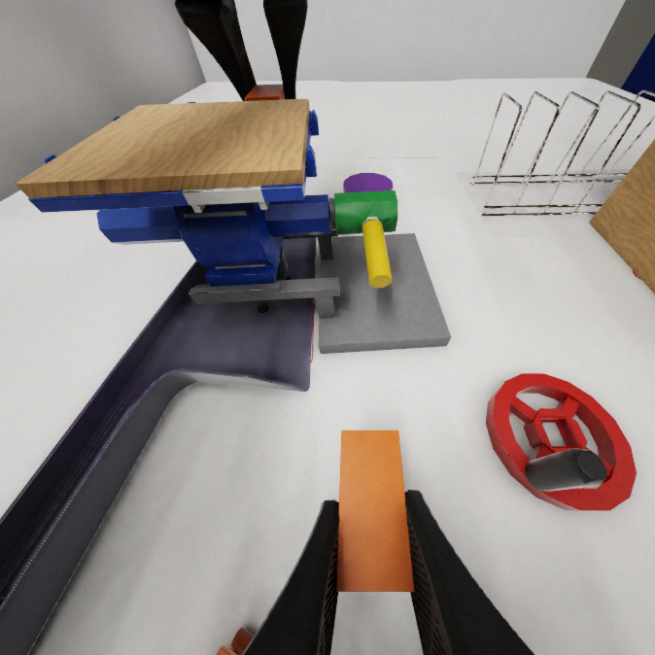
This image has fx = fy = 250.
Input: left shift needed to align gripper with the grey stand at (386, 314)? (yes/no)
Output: no
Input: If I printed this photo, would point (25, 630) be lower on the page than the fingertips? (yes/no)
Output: yes
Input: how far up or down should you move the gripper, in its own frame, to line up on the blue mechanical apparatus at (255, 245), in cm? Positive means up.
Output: 11.5
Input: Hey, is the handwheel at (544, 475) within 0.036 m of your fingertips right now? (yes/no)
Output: no
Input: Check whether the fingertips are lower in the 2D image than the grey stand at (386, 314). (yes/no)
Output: yes
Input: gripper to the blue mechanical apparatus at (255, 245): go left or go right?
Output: left
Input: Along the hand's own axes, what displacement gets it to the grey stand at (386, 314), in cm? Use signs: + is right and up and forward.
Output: [1.8, 6.8, 11.1]
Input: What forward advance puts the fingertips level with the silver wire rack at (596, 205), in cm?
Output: 22.4
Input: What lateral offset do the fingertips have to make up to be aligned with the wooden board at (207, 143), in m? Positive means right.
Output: -0.077
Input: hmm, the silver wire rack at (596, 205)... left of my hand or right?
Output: right
